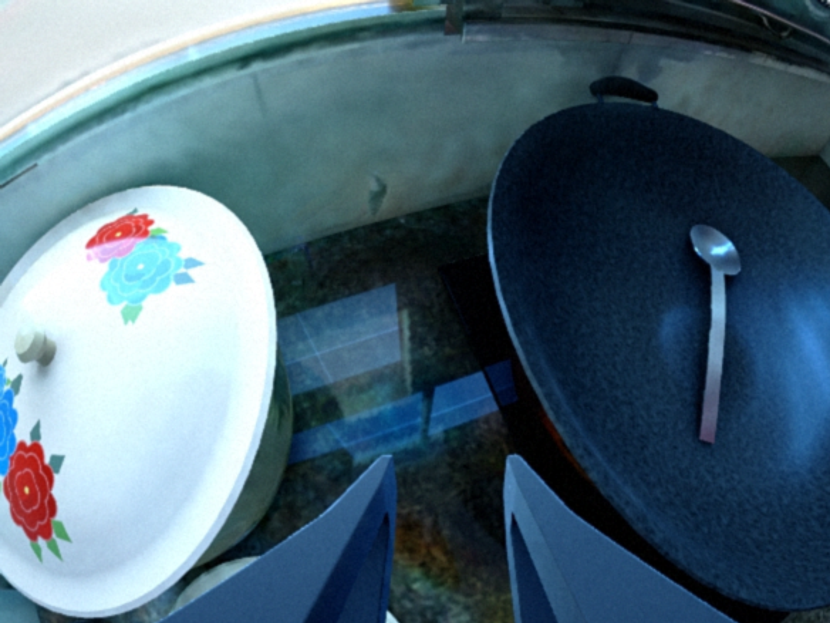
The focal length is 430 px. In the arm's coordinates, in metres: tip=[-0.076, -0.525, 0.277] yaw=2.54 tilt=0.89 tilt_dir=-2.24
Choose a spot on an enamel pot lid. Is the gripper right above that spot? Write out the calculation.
Enamel pot lid: pixel (88, 367)
Spot straight below the gripper: (428, 507)
Error right in the picture ≈ -0.173 m
Error up in the picture ≈ 0.039 m
Picture right, in the arm's axes = (cos(yaw), sin(yaw)) = (cos(2.54), sin(2.54)) = (-0.824, 0.566)
Picture up, in the arm's axes = (-sin(yaw), cos(yaw)) = (-0.566, -0.824)
Move = error right × picture right + error up × picture up = -0.173 × (-0.824, 0.566) + 0.039 × (-0.566, -0.824) = (0.120, -0.130) m
Goal = tip + move = (-0.076, -0.525) + (0.120, -0.130) = (0.044, -0.655) m
Length of the move = √(0.120² + (-0.130)²) = 0.177 m
Lined up (within 0.02 m)? 0.177 ≥ 0.02, so no
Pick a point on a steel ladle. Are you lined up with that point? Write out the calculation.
Steel ladle: pixel (725, 258)
Spot straight below the gripper: (428, 507)
Error right in the picture ≈ 0.248 m
Error up in the picture ≈ 0.183 m
Picture right, in the arm's axes = (cos(yaw), sin(yaw)) = (cos(2.54), sin(2.54)) = (-0.824, 0.566)
Picture up, in the arm's axes = (-sin(yaw), cos(yaw)) = (-0.566, -0.824)
Move = error right × picture right + error up × picture up = 0.248 × (-0.824, 0.566) + 0.183 × (-0.566, -0.824) = (-0.308, -0.010) m
Goal = tip + move = (-0.076, -0.525) + (-0.308, -0.010) = (-0.384, -0.535) m
Length of the move = √((-0.308)² + (-0.010)²) = 0.308 m
Lined up (within 0.02 m)? 0.308 ≥ 0.02, so no
